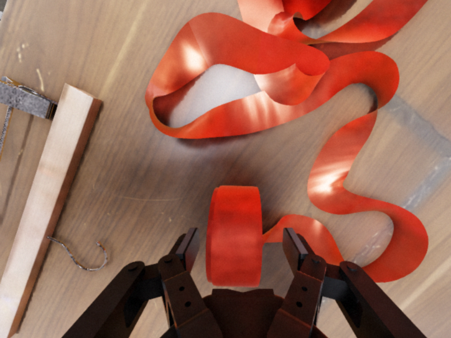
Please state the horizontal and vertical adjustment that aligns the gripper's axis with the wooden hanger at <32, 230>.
left by 238 millimeters, then down by 16 millimeters
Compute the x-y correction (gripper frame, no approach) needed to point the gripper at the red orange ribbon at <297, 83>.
right by 51 millimeters, then up by 135 millimeters
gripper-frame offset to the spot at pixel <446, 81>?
right by 210 millimeters, then up by 143 millimeters, then forward by 47 millimeters
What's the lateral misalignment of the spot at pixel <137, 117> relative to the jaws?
left by 111 millimeters
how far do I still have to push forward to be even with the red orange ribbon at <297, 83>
27 millimeters
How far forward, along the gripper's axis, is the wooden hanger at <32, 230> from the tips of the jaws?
35 millimeters
